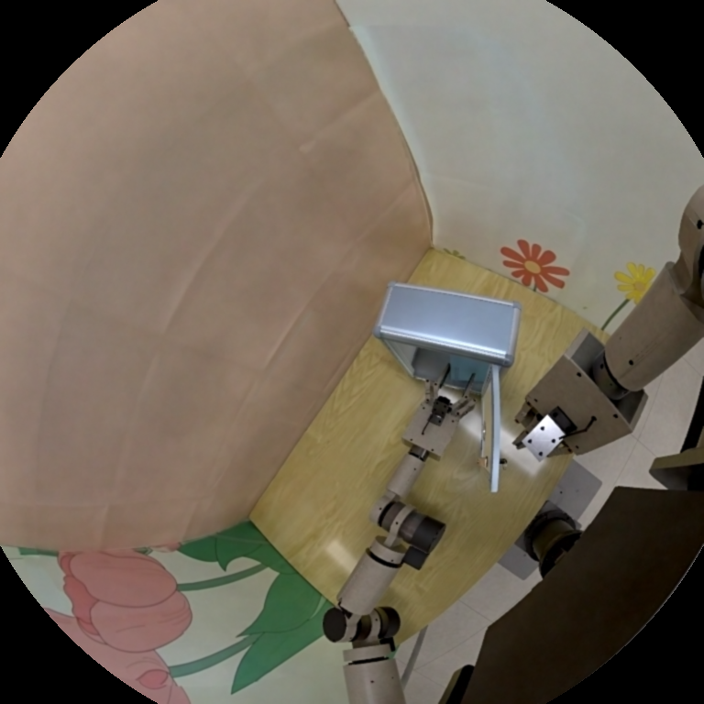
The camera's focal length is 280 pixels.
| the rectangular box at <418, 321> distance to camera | 39.2 centimeters |
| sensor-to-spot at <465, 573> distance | 45.9 centimeters |
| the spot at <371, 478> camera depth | 62.3 centimeters |
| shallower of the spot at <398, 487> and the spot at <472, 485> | the spot at <398, 487> |
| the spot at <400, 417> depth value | 64.3 centimeters |
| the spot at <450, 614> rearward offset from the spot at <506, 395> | 36.0 centimeters |
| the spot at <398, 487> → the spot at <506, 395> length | 33.1 centimeters |
